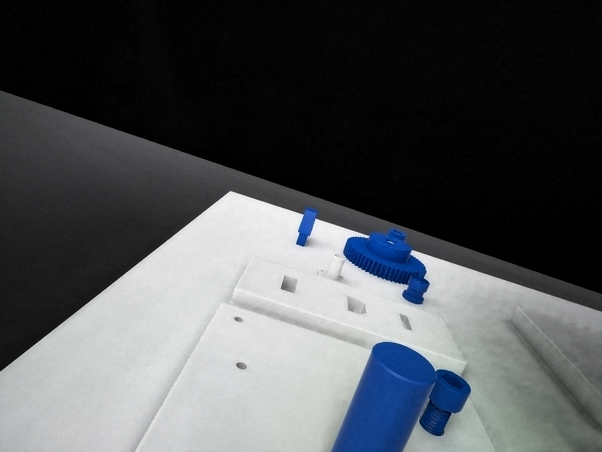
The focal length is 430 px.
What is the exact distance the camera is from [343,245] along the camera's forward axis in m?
0.352

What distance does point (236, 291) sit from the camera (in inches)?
7.95

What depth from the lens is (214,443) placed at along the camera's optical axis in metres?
0.114

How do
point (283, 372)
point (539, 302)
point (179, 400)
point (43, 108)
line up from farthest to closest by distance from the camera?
point (43, 108) → point (539, 302) → point (283, 372) → point (179, 400)

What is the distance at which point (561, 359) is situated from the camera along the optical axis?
0.776 ft

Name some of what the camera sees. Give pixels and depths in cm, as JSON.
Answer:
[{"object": "blue peg", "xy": [390, 392], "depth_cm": 9.6}]

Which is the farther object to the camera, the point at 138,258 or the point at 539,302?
the point at 539,302

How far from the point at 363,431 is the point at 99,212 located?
23.3cm

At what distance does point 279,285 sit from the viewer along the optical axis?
0.220 m

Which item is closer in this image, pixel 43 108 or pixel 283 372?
pixel 283 372

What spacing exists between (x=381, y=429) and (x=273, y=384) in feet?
0.178

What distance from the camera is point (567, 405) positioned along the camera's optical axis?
8.36 inches

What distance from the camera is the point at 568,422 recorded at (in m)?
0.197

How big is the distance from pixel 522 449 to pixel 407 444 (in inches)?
2.48

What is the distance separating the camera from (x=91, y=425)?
117 mm

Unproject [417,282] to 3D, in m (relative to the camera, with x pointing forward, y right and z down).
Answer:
(0.275, 0.074, 0.036)

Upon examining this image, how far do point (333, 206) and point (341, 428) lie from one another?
1.361ft

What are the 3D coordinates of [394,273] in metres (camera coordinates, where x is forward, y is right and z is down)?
(0.302, 0.066, 0.034)
